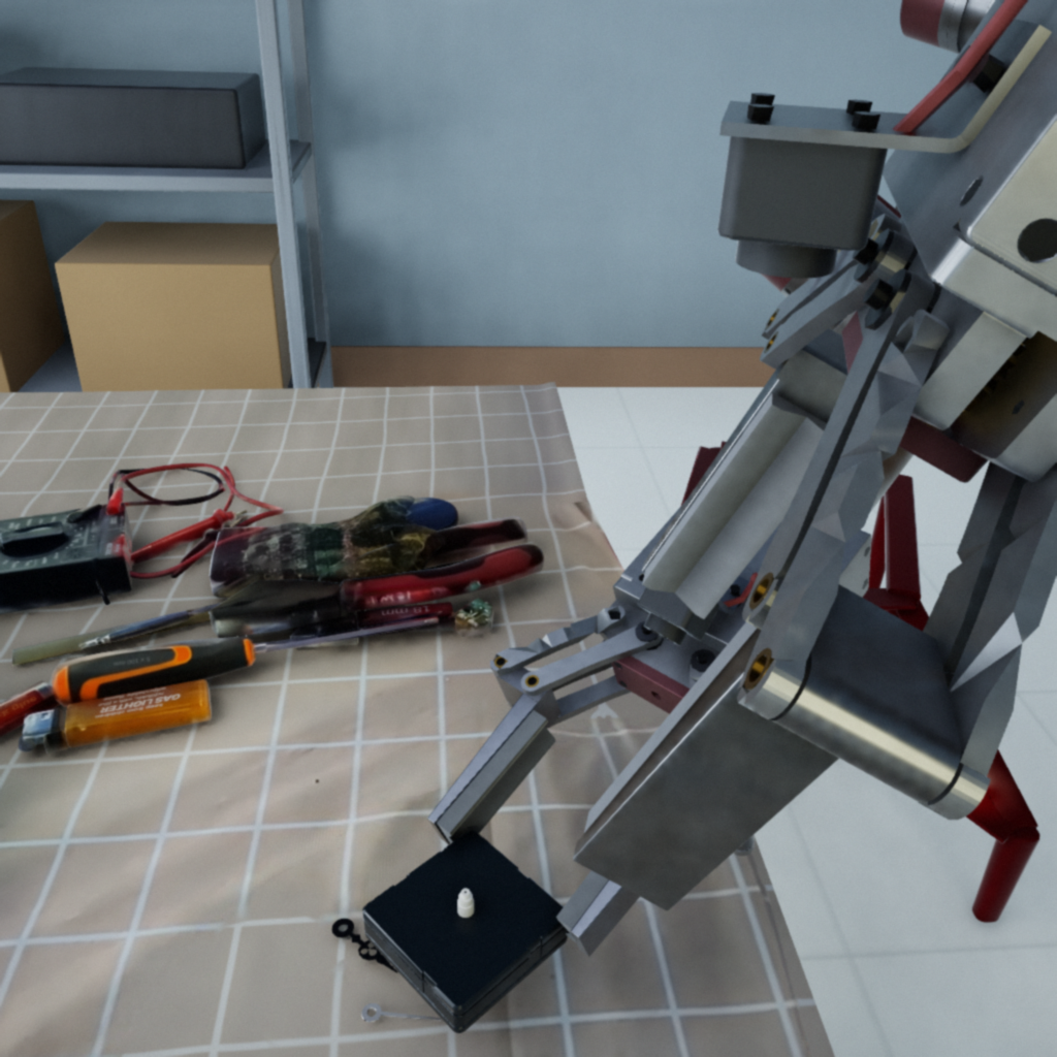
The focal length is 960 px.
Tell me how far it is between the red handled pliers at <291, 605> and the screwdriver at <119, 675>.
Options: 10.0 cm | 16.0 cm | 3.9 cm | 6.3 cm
10.0 cm
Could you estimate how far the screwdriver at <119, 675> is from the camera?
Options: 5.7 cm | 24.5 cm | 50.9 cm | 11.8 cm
50.9 cm
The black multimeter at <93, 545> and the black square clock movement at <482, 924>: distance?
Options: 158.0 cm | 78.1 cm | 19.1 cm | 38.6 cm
38.6 cm
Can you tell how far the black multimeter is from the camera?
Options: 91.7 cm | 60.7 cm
60.7 cm
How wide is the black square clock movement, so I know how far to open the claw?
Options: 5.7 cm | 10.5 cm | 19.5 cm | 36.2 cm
5.7 cm
